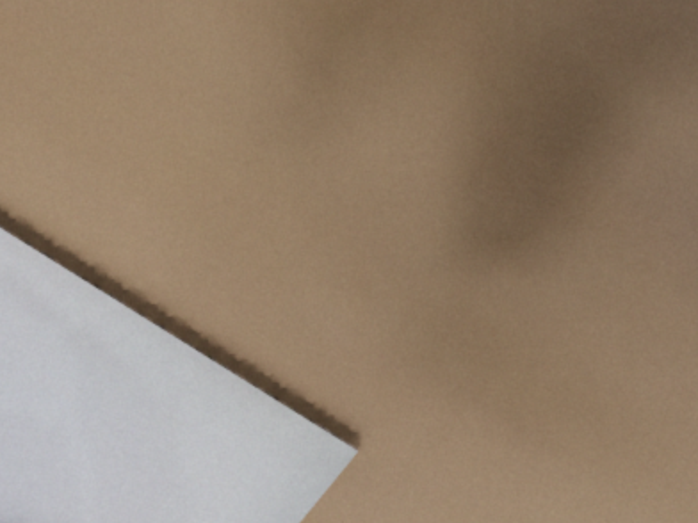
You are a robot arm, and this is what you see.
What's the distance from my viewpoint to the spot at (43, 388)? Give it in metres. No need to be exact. 0.21 metres
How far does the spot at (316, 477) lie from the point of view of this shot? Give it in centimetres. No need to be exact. 22 centimetres
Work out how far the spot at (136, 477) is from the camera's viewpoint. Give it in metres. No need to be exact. 0.21 metres
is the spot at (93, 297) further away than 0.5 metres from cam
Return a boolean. false
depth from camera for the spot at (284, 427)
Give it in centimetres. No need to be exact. 21 centimetres
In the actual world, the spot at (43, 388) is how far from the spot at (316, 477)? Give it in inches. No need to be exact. 2 inches
